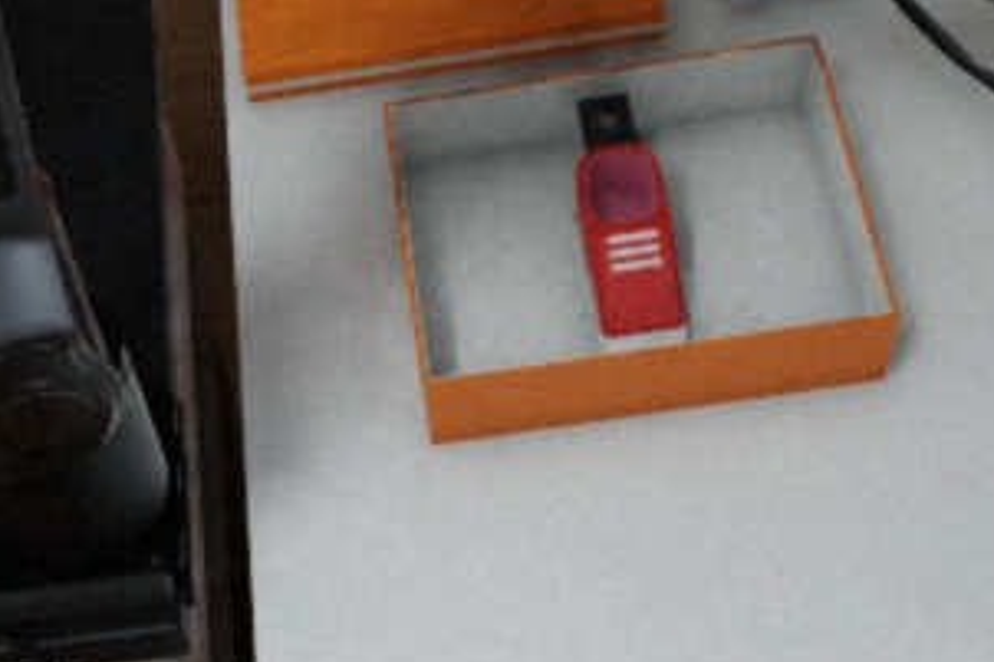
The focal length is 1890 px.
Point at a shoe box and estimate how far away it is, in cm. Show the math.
Pixel: (478, 215)
Edges: (404, 272), (868, 204)
Size in pixels = sqrt((868 - 404)^2 + (272 - 204)^2) = 469 px
Real size ≈ 19.4 cm
Depth = focal length * real size / size in pixels = 1890 * 19.4 / 469 = 78.2 cm
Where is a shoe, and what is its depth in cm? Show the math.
Pixel: (640, 288)
Edges: (576, 229), (670, 214)
Size in pixels = sqrt((670 - 576)^2 + (229 - 214)^2) = 95 px
Real size ≈ 3.9 cm
Depth = focal length * real size / size in pixels = 1890 * 3.9 / 95 = 77.6 cm
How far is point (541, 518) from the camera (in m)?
0.758
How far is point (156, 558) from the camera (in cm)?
70.2
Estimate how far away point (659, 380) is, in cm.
75.2
